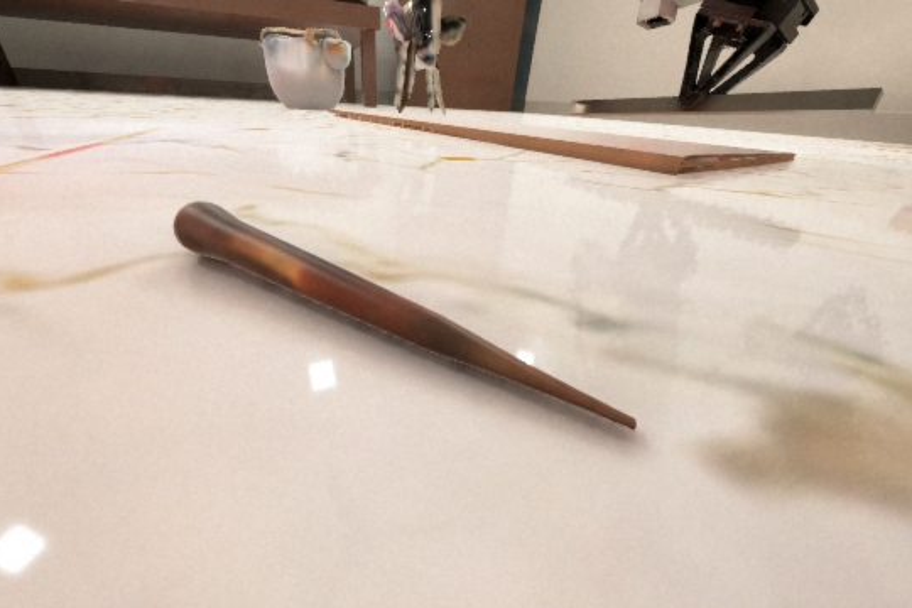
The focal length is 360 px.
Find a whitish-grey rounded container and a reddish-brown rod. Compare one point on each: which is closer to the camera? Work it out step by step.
Whitish-grey rounded container: at (291, 76), depth ≈ 95.0 cm
Reddish-brown rod: at (281, 260), depth ≈ 7.6 cm
Depths: 7.6 < 95.0
Answer: reddish-brown rod
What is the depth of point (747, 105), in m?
0.329
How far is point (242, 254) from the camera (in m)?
0.081
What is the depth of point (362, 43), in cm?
158.1
